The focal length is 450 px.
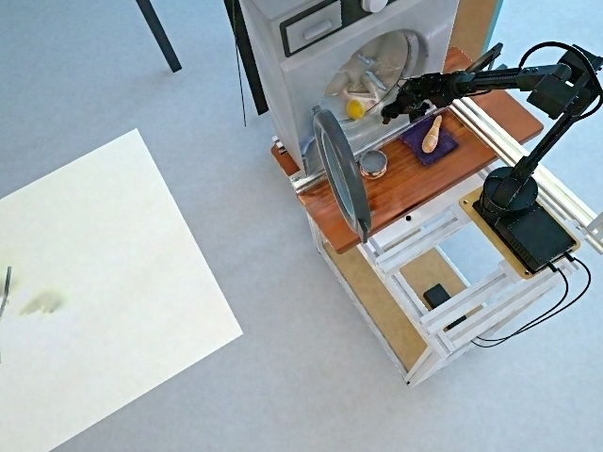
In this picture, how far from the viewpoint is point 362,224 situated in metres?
0.771

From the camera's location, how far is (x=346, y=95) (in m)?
1.083

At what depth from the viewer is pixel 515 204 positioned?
863 millimetres

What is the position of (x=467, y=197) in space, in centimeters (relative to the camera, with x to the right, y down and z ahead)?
(36.6, -6.3, 97.9)

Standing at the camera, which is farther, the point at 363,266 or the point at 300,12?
the point at 363,266

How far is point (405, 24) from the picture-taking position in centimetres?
82.5

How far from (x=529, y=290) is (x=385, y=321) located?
639mm

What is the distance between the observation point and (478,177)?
3.552 feet

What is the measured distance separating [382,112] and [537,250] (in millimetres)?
416

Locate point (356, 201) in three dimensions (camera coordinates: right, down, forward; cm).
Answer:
(9.3, -4.2, 75.0)

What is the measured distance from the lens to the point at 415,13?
81.8 cm

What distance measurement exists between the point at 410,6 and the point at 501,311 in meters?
0.634

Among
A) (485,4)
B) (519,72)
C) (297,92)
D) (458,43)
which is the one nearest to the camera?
(519,72)

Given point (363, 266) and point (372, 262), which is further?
point (363, 266)

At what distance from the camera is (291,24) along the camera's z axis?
70.6 cm

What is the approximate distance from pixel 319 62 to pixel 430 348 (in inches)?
24.85

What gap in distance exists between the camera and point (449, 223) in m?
0.991
